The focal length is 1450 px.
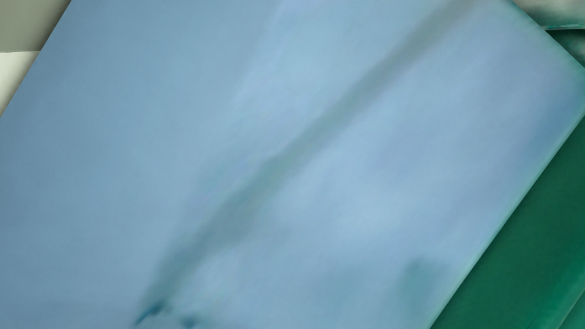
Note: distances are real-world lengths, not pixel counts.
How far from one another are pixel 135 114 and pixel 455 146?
0.343 ft

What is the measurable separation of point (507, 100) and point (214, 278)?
0.111 metres

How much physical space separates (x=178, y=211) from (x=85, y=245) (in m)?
0.033

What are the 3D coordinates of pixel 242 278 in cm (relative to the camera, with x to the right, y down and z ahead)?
(-1.6, 3.7, 47.3)

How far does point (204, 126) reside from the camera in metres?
0.473

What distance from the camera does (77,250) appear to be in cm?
47.7

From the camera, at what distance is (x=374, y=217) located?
469mm

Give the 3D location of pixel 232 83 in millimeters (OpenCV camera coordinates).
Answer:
(-19, -26, 472)

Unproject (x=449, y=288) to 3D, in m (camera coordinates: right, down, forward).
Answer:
(0.051, 0.040, 0.469)

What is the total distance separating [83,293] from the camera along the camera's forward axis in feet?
1.565

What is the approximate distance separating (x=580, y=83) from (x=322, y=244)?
97 mm

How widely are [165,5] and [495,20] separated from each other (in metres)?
0.106

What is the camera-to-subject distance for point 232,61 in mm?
472

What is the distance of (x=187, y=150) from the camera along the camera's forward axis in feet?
1.553

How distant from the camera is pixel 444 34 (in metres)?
0.466

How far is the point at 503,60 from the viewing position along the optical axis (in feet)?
1.525

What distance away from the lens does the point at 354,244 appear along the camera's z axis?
470 millimetres

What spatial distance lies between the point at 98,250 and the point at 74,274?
0.011m
